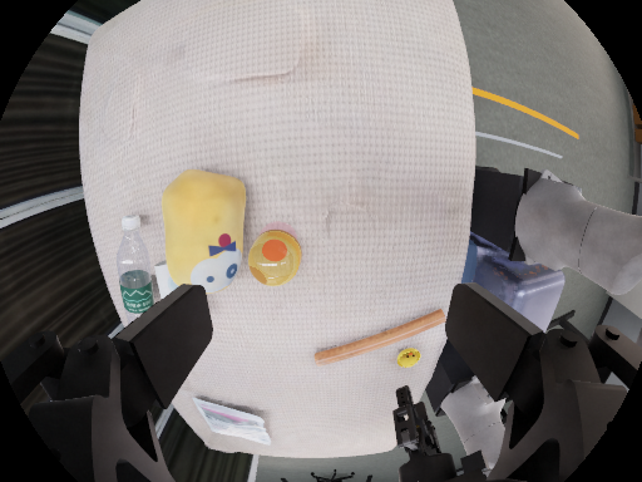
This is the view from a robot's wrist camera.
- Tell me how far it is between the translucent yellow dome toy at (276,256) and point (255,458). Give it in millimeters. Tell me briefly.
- Close to 971 mm.
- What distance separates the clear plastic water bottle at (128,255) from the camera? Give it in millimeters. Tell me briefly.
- 276 mm, roughly.
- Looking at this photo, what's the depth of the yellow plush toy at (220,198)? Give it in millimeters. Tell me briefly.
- Maybe 256 mm.
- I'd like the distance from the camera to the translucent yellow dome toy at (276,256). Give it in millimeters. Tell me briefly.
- Roughly 277 mm from the viewpoint.
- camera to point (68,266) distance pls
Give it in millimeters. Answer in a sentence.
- It's 430 mm away.
